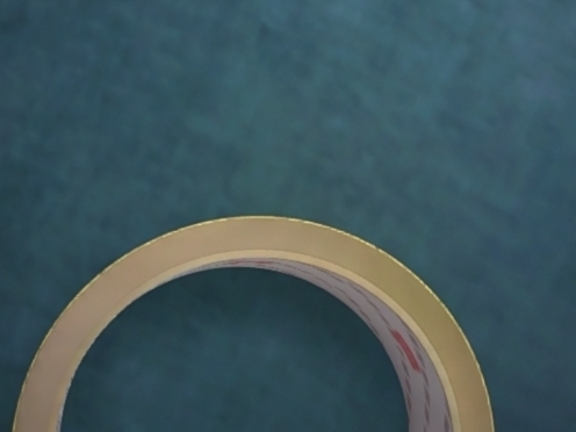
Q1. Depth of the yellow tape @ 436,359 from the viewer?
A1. Depth: 36.1 cm.

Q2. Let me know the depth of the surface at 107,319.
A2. 35.7 cm.

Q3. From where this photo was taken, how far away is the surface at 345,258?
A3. Estimated at 36.1 cm.

